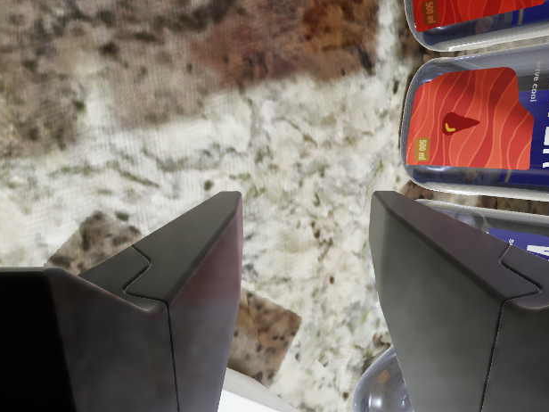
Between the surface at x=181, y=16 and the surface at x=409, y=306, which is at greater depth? the surface at x=181, y=16
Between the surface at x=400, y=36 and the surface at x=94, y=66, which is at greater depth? the surface at x=400, y=36
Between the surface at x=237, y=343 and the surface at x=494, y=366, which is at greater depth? the surface at x=237, y=343
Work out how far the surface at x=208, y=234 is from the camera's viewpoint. approx. 7.9 centimetres
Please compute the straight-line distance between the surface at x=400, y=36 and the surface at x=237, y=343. approx. 15.5 centimetres
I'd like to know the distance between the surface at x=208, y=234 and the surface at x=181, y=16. approx. 14.3 centimetres
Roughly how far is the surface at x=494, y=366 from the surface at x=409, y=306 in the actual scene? approx. 2.5 centimetres
